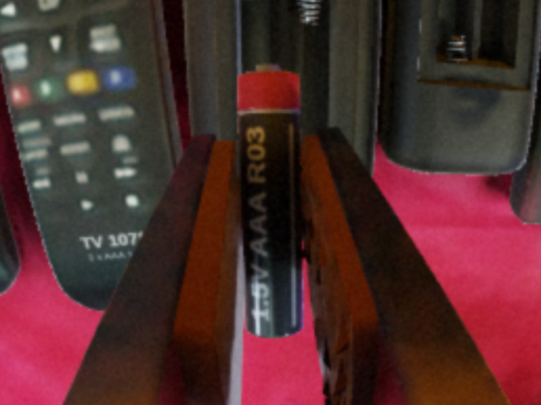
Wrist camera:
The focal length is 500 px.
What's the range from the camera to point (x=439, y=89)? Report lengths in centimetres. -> 11.4
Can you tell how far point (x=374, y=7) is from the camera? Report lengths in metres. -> 0.109
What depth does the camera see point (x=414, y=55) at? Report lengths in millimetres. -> 112
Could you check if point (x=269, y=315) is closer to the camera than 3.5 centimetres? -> No
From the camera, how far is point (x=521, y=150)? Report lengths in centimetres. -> 12.2
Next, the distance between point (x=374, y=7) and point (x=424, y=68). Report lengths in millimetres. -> 19
